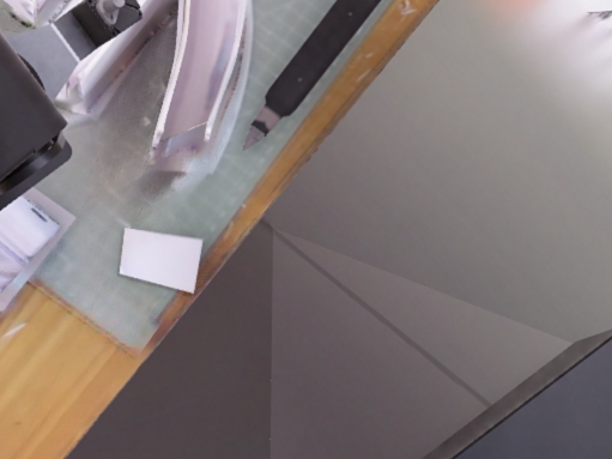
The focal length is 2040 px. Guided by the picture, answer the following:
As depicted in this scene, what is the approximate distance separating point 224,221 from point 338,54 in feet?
0.411

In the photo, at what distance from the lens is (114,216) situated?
1.257 m

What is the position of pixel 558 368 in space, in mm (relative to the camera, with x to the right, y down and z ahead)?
(225, 123, 1820)

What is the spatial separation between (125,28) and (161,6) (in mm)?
198

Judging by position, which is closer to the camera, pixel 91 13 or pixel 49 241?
pixel 91 13

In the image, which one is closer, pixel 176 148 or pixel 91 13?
pixel 91 13

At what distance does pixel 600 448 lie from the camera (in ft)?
5.715

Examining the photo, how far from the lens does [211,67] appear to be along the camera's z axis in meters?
1.270

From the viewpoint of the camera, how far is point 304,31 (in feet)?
4.208

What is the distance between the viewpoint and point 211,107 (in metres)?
1.267

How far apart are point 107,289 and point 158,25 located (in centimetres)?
16.8

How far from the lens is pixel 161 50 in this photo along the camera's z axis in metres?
1.273

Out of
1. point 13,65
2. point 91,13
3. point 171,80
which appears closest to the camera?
point 13,65

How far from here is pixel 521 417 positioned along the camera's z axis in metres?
1.740

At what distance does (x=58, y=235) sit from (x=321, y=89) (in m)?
0.188

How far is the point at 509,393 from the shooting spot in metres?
1.932

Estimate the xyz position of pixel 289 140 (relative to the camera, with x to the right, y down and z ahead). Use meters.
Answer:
(-0.010, -0.055, 1.273)
